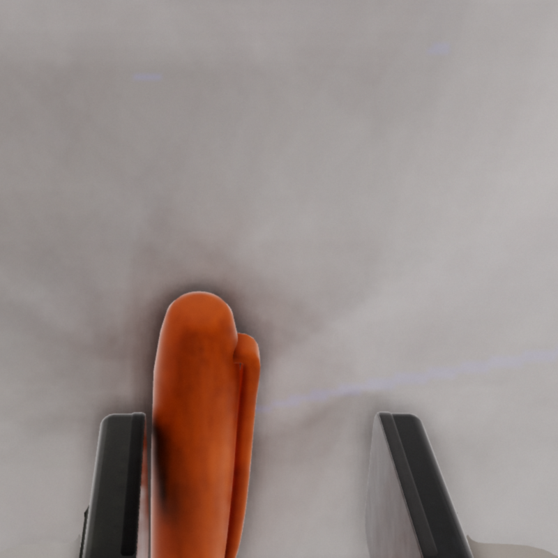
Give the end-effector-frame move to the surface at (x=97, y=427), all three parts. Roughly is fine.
left by 1 in, then up by 0 in, then forward by 0 in
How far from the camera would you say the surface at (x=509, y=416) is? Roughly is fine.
6 in
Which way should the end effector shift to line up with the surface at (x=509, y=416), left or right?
right
